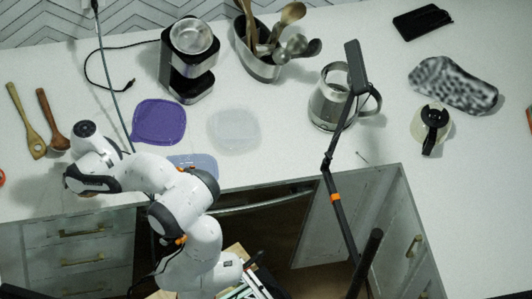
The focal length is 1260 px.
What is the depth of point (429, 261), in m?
4.05
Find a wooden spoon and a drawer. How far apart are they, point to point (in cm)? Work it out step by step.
Wooden spoon: pixel (296, 9), depth ≈ 400.0 cm
Drawer: pixel (80, 250), depth ≈ 424.6 cm
Offset in the image plane ≈ 104.2 cm
Depth offset = 424.6 - 400.0 = 24.6 cm
Straight-line distance = √(offset in the image plane² + depth offset²) = √(104.2² + 24.6²) = 107.1 cm
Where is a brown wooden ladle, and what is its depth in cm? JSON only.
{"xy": [63, 142], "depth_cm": 404.8}
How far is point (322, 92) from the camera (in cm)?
398.2
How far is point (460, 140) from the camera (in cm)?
413.9
